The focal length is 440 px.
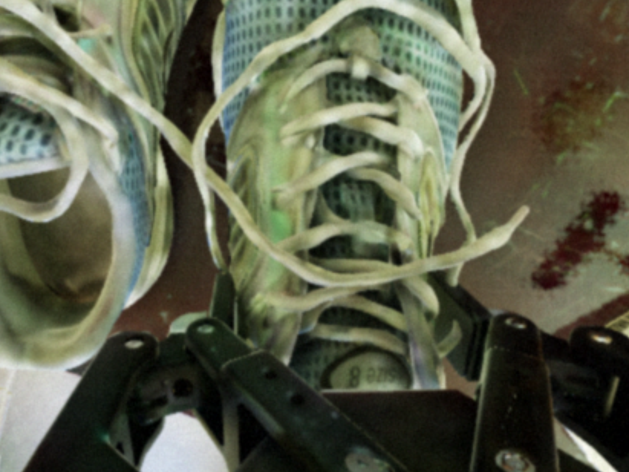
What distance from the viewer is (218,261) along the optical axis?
0.14 meters

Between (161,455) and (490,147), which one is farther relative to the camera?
(161,455)

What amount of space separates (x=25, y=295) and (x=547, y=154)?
27.9cm

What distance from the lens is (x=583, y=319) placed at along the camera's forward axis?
0.30 m

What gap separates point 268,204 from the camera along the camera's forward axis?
134 millimetres

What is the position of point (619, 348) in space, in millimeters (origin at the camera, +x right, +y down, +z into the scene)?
(73, 28, 119)

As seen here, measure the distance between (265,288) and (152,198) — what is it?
0.07m

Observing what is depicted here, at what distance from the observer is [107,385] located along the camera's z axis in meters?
0.09

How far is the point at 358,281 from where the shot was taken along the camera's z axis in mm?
121

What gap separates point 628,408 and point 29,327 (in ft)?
0.65

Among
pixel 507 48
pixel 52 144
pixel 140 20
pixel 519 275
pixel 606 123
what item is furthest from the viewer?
pixel 519 275

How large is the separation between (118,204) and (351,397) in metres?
0.09

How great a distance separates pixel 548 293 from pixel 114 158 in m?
0.27

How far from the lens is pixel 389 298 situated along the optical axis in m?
0.14

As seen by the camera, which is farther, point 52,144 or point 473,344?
point 473,344

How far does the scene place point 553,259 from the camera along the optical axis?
11.24 inches

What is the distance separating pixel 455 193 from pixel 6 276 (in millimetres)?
198

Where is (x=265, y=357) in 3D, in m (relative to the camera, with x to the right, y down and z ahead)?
(-0.011, 0.027, 0.096)

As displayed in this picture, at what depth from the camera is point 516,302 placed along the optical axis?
11.51 inches

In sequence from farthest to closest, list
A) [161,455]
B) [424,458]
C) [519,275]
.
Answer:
[161,455], [519,275], [424,458]

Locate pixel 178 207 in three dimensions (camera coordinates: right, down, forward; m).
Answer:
(-0.077, -0.016, 0.236)

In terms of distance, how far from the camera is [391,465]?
71mm

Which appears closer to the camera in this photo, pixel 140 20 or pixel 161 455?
pixel 140 20
